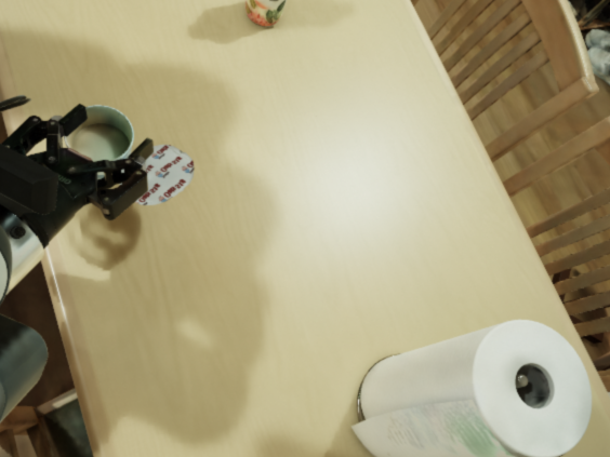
### Please compute the straight-line distance between the chair at x=555, y=18 and the white paper towel roll at x=445, y=379. In m, please.
0.785 metres

### quick q: the white paper towel roll at x=445, y=379 farther from cam than the surface at x=84, y=273?
nope

### Can you measure the surface at x=566, y=325 to the surface at x=566, y=273, in m?
1.044 metres

### does the chair at x=555, y=18 sit closer to the lens than the surface at x=141, y=215 does
nope

### What is the distance between the camera and the surface at x=39, y=94, in m?
0.780 metres

### What distance separates the surface at x=566, y=273 from the camera, in m?
1.839 metres

### Need to know the nearer one: the surface at x=194, y=330 or the surface at x=566, y=325.
the surface at x=194, y=330

